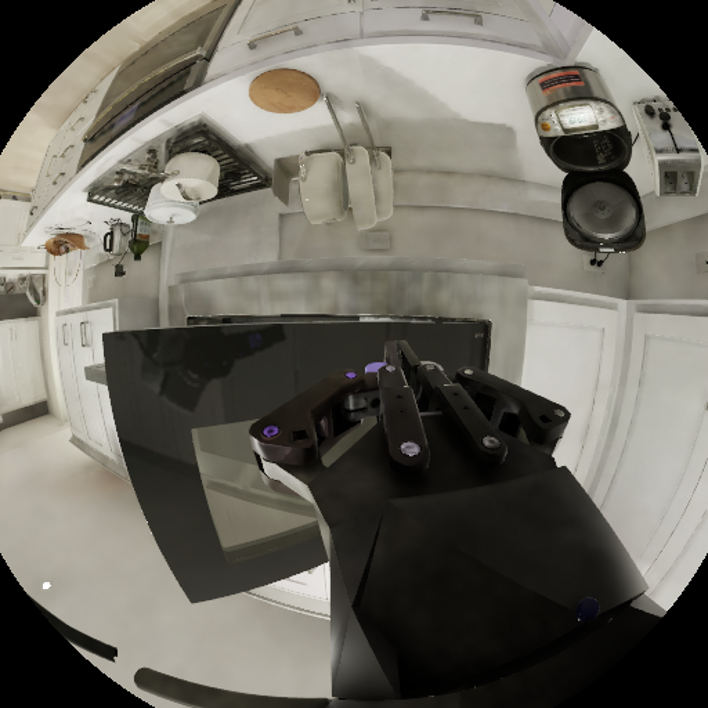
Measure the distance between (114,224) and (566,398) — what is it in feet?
7.59

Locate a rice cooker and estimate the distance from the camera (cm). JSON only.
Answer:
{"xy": [616, 206], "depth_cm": 40.0}

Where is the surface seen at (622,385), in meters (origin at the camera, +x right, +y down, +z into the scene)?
(0.875, 0.101, 0.607)

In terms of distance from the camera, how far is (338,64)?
38.7cm

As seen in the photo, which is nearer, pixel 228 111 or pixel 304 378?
pixel 304 378

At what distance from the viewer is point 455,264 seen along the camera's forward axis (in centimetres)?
45.2

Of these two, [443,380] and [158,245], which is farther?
[158,245]

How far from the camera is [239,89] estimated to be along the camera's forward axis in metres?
0.43

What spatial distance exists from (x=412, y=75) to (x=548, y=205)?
782mm

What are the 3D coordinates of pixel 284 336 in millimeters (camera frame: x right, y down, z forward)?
(-60, -15, 236)

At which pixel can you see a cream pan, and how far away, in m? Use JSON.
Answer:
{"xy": [358, 179], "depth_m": 0.697}

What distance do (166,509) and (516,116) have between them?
1.06m

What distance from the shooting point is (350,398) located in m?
0.12

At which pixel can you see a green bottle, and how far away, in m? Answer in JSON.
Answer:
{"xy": [141, 244], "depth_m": 1.115}

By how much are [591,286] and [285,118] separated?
1.30 m

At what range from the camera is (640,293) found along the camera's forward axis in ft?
2.40

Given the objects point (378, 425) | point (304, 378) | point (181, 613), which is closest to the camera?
point (378, 425)

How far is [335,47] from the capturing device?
339 millimetres

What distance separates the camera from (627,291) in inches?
32.04

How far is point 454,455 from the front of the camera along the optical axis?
0.08 m
